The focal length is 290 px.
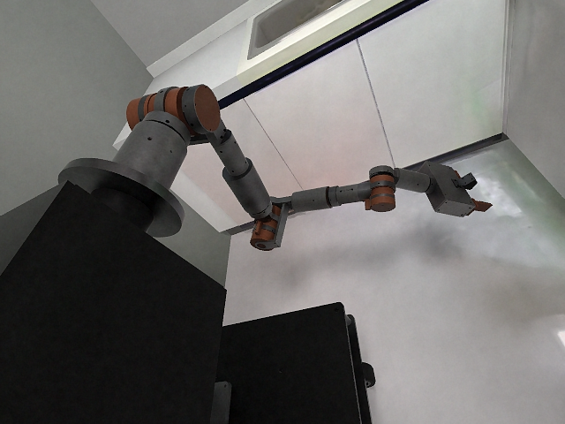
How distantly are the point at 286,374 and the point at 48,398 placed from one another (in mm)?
554

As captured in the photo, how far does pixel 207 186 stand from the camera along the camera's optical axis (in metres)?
1.328

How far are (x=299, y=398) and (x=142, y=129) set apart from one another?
2.065 ft

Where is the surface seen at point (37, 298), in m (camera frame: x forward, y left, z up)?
(0.242, 0.203, -0.071)

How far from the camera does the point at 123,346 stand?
29.5 cm

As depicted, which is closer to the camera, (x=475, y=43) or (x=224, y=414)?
(x=224, y=414)

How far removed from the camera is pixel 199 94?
511mm

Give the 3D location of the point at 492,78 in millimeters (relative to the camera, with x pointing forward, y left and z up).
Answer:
(971, -697, 445)

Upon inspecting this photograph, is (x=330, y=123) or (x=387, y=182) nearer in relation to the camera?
(x=387, y=182)

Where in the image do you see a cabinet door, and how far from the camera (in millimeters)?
[462,65], 940 millimeters

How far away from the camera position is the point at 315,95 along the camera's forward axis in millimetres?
1010

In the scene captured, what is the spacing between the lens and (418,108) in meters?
1.050

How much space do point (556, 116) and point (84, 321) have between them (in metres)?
1.130

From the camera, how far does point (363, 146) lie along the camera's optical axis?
1171 mm

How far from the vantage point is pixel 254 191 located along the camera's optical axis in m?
0.669

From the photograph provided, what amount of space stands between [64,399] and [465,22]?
1171 millimetres

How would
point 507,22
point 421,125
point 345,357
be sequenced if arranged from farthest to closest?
point 421,125, point 507,22, point 345,357

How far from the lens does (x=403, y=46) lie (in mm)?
895
